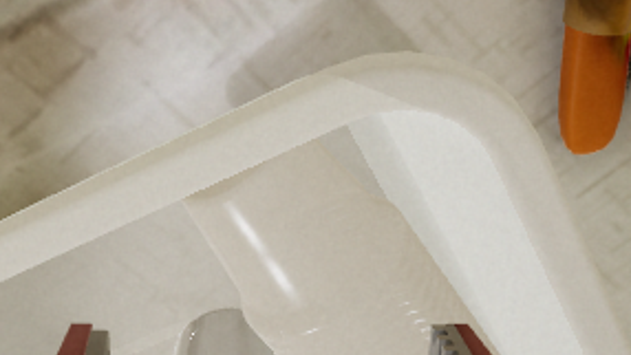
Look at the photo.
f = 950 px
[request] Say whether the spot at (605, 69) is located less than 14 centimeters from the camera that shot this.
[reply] No
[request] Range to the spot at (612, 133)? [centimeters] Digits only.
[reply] 23.8
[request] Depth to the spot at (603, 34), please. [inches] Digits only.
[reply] 8.4
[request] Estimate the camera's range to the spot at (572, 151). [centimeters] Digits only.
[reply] 23.9
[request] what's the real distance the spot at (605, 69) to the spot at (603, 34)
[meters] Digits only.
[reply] 0.014
